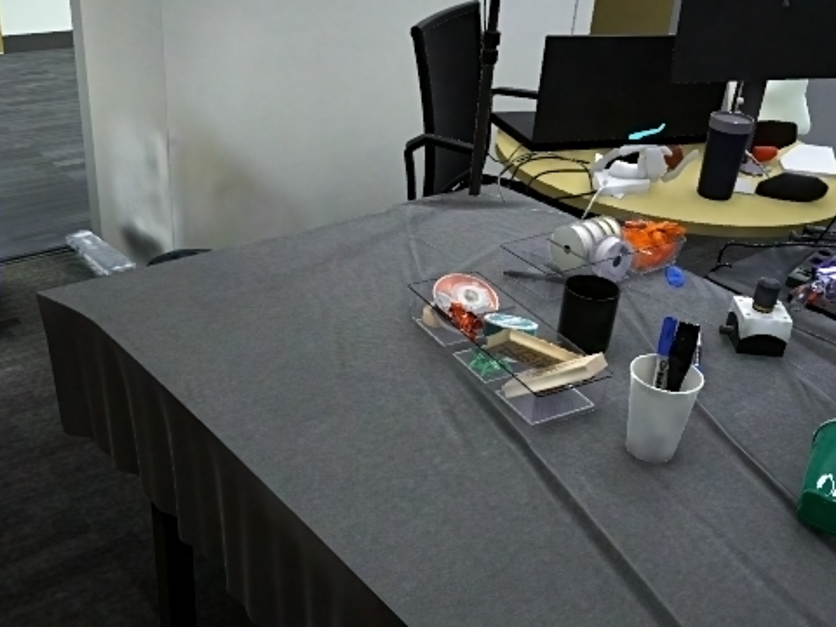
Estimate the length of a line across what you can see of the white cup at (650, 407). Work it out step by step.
Actual size ~ 7.3 cm
Edges: (628, 400), (687, 419)
Size in pixels = sqrt((687 - 628)**2 + (419 - 400)**2) = 62 px
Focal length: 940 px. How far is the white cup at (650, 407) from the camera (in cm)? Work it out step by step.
Distance from the camera = focal length * actual size / size in pixels = 940 * 7.3 / 62 = 110.7 cm
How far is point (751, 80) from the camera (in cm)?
219.3
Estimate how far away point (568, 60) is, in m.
2.168
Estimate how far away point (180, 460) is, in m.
1.268
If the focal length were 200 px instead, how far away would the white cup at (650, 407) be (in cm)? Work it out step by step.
Distance from the camera = focal length * actual size / size in pixels = 200 * 7.3 / 62 = 23.5 cm
